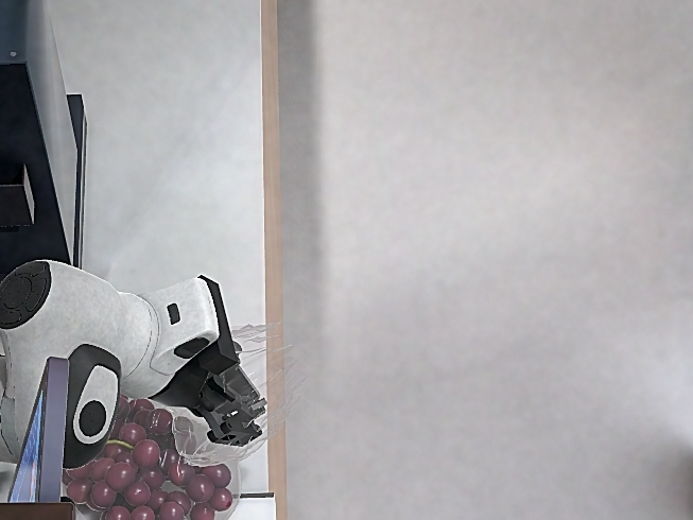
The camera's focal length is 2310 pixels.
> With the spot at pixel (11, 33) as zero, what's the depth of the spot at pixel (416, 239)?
~132 centimetres.
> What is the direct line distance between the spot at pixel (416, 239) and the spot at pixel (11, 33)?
~140 centimetres.
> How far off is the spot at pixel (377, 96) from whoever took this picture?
~362 centimetres.
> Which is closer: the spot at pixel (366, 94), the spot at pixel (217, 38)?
The spot at pixel (217, 38).
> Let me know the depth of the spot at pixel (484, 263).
~344 centimetres.
